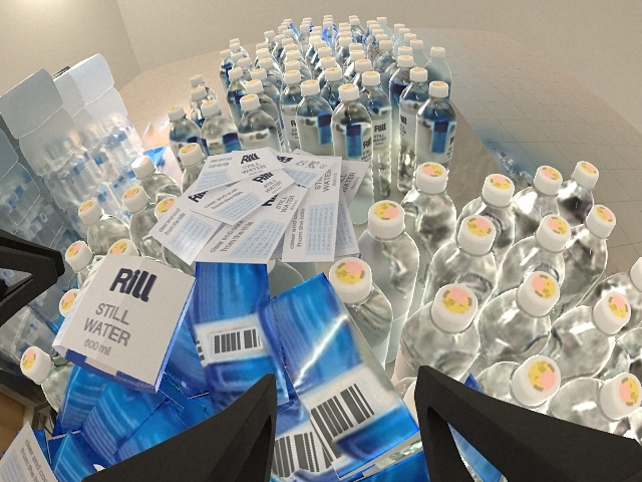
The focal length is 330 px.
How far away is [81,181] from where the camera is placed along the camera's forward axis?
135.9cm

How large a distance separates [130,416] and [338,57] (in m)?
0.736

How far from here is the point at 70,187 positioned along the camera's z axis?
1289 mm

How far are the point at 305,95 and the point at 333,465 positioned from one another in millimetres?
455

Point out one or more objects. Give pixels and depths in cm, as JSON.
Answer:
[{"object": "shrink wrapped bottle pack", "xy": [81, 182], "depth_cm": 135.8}]

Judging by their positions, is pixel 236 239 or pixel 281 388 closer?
pixel 281 388

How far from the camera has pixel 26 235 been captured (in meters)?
1.195

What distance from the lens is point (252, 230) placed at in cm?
22.2

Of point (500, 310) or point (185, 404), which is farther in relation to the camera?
point (500, 310)

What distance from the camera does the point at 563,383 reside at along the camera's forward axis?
0.655 ft

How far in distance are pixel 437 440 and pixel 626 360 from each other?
23.2 cm

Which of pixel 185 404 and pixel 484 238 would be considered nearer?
pixel 185 404

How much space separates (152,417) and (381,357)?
19.2 cm

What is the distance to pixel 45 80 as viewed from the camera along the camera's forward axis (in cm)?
102.7

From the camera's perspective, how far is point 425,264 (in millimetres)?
322

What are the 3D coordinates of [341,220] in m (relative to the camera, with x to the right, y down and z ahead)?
(0.015, -0.015, 0.232)

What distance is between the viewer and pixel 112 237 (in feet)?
1.093

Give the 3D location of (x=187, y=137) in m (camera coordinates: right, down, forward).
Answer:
(-0.217, -0.168, 0.482)
